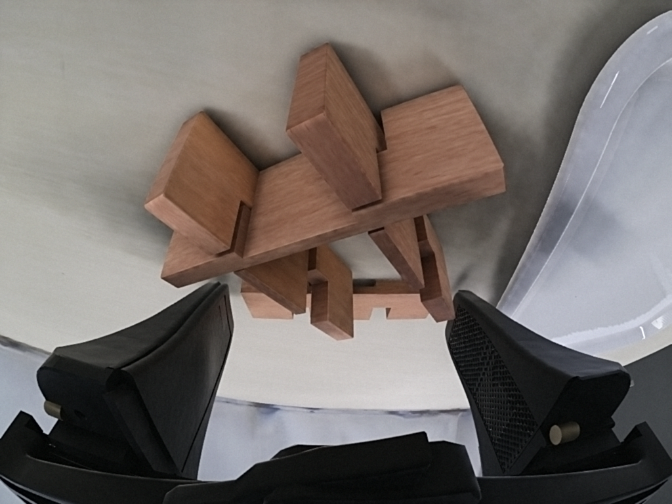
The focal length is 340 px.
| lens-to-pixel (209, 352) distance | 9.3 cm |
| more remote of pixel (571, 230) and the notched wooden stick at pixel (335, 117) | Pixel (571, 230) |
| est. distance the notched wooden stick at pixel (335, 117) to pixel (468, 237) | 7.5 cm |
